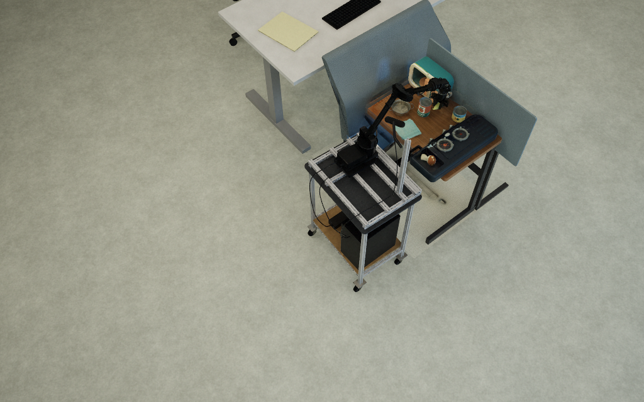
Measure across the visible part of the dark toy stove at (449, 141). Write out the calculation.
True span ≈ 19.9 cm
Edges: (442, 130), (464, 161)
Span in pixels = sqrt((464 - 442)^2 + (161 - 130)^2) = 38 px
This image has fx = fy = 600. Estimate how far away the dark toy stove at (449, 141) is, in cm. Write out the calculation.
Depth = focal length * true span / span in pixels = 600 * 19.9 / 38 = 314.2 cm
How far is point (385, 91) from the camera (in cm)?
325.3
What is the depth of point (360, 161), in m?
2.865
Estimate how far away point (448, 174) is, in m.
2.881
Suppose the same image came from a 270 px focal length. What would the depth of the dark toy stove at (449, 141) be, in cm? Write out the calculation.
Depth = focal length * true span / span in pixels = 270 * 19.9 / 38 = 141.4 cm
